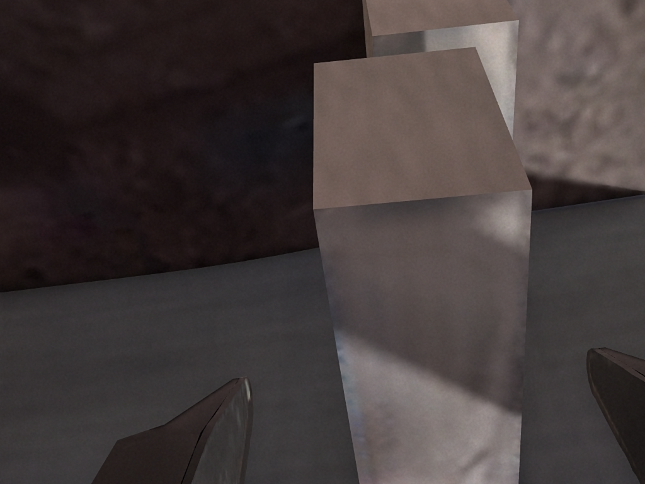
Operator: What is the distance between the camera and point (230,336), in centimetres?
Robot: Its depth is about 18.9 centimetres.
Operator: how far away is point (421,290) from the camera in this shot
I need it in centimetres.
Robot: Roughly 9.8 centimetres from the viewpoint.
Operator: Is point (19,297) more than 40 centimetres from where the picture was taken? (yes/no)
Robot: No
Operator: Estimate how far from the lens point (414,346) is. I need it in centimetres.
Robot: About 10.4 centimetres from the camera.
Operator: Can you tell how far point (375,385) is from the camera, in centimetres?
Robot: Approximately 10.8 centimetres.
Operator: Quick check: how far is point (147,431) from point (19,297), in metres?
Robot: Roughly 0.124 metres in a straight line.
